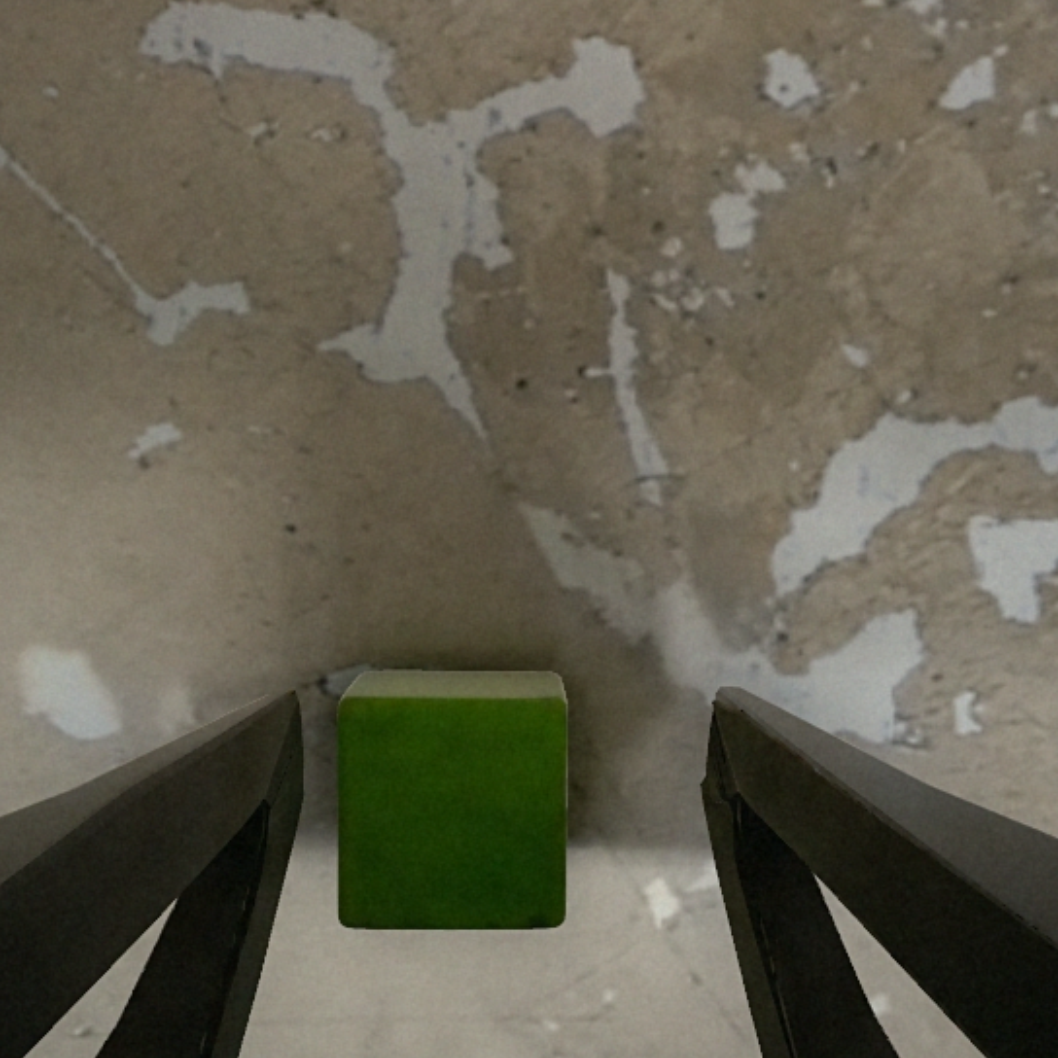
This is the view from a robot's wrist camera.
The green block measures 2.9 cm across.
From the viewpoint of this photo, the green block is 9.3 cm away.
